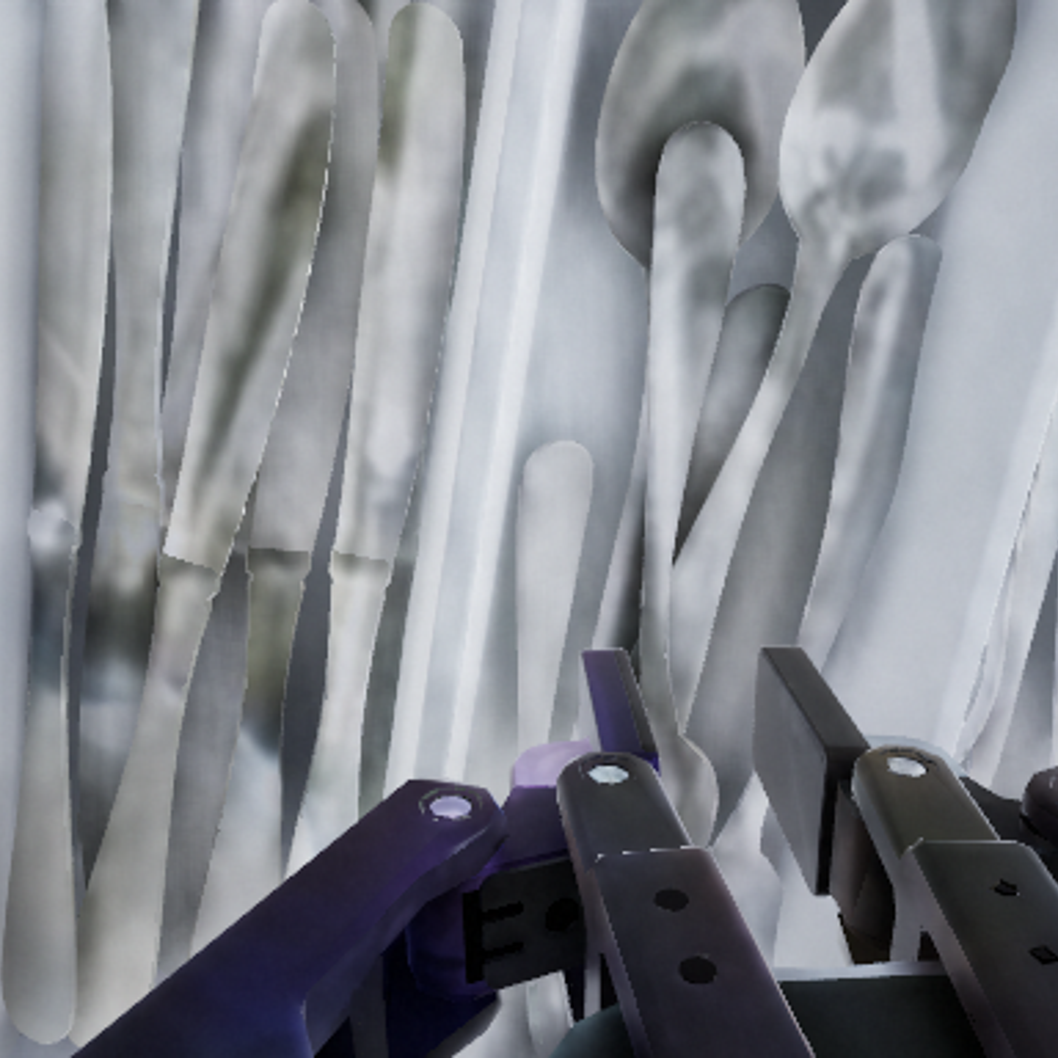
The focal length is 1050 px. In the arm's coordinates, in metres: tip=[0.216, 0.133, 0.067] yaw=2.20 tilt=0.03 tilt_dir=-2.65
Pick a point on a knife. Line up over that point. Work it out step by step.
Knife: pixel (373, 467)
Where the gripper would land: (649, 615)
Offset right in the image ≈ -0.054 m
Offset up in the image ≈ 0.029 m
Image right, in the arm's axes = (cos(yaw), sin(yaw)) = (cos(2.20), sin(2.20)) = (-0.589, 0.808)
Image up, in the arm's axes = (-sin(yaw), cos(yaw)) = (-0.808, -0.589)
Move = offset right × image right + offset up × image up = -0.054 × (-0.589, 0.808) + 0.029 × (-0.808, -0.589) = (0.008, -0.061) m
Goal = tip + move = (0.216, 0.133) + (0.008, -0.061) = (0.224, 0.072) m
Length of the move = √(0.008² + (-0.061)²) = 0.062 m
Lined up already (within 0.02 m)? 0.062 ≥ 0.02, so no
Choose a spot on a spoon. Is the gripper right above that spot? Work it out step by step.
Spoon: pixel (701, 150)
Where the gripper would land: (649, 615)
Offset right in the image ≈ 0.008 m
Offset up in the image ≈ 0.089 m
Image right, in the arm's axes = (cos(yaw), sin(yaw)) = (cos(2.20), sin(2.20)) = (-0.589, 0.808)
Image up, in the arm's axes = (-sin(yaw), cos(yaw)) = (-0.808, -0.589)
Move = offset right × image right + offset up × image up = 0.008 × (-0.589, 0.808) + 0.089 × (-0.808, -0.589) = (-0.077, -0.046) m
Goal = tip + move = (0.216, 0.133) + (-0.077, -0.046) = (0.139, 0.087) m
Length of the move = √((-0.077)² + (-0.046)²) = 0.090 m
Lined up (within 0.02 m)? 0.090 ≥ 0.02, so no
